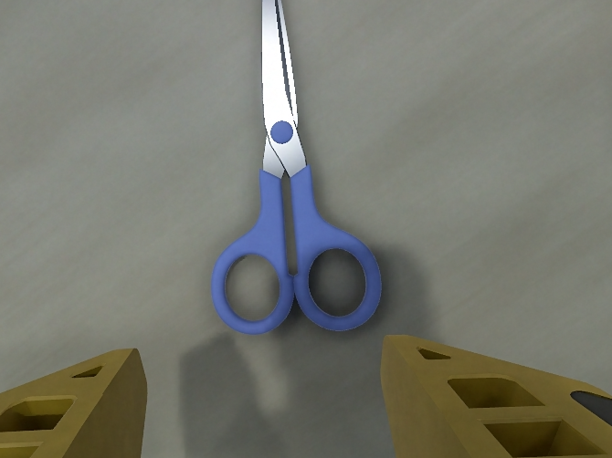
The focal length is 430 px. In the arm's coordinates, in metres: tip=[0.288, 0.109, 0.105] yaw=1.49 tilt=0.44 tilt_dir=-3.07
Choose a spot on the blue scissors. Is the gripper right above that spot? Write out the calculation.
Blue scissors: at (276, 123)
Where the gripper would land: (275, 282)
Gap right in the picture: about 0.004 m
Gap up in the picture: about 0.062 m
Picture right, in the arm's axes = (cos(yaw), sin(yaw)) = (cos(1.49), sin(1.49)) = (0.081, 0.997)
Picture up, in the arm's axes = (-sin(yaw), cos(yaw)) = (-0.997, 0.081)
Move = gap right * picture right + gap up * picture up = 0.004 * (0.081, 0.997) + 0.062 * (-0.997, 0.081) = (-0.061, 0.009) m
Target = tip + move = (0.288, 0.109) + (-0.061, 0.009) = (0.227, 0.118) m
Length of the move = sqrt((-0.061)^2 + 0.009^2) = 0.062 m
Lined up (within 0.02 m)? 0.062 >= 0.02, so no
